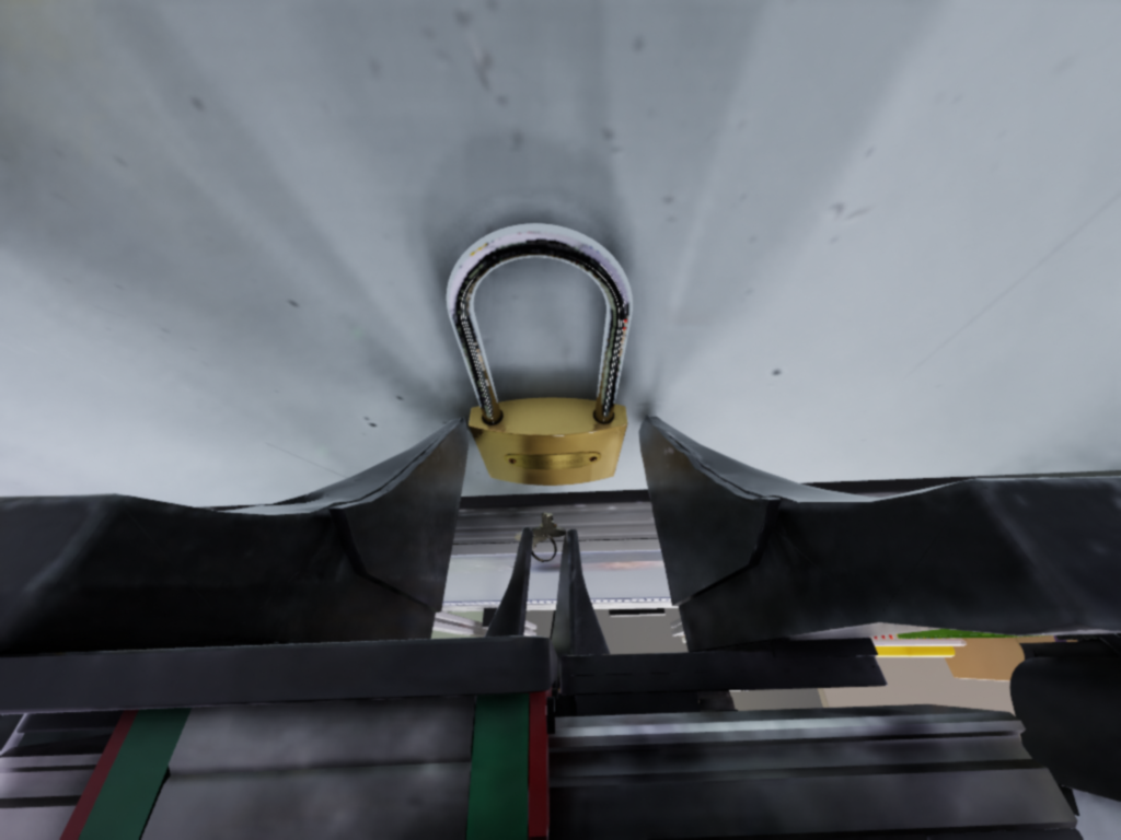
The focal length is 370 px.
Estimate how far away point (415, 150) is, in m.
0.071
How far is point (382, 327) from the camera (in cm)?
10.8
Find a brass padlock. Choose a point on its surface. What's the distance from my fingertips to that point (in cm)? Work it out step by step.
Where the fingertips would meet: pixel (552, 414), depth ≈ 14.2 cm
Brass padlock: pixel (588, 447), depth ≈ 13.8 cm
Ahead = object depth - fingertip depth = 13.8 - 14.2 = -0.4 cm
Right of the fingertips ≈ 1.4 cm
Down from the fingertips ≈ 1.3 cm
Total distance = sqrt(ahead^2 + right^2 + down^2) = sqrt((-0.4)^2 + 1.4^2 + 1.3^2) = 2.0 cm
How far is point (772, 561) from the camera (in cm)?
6.6
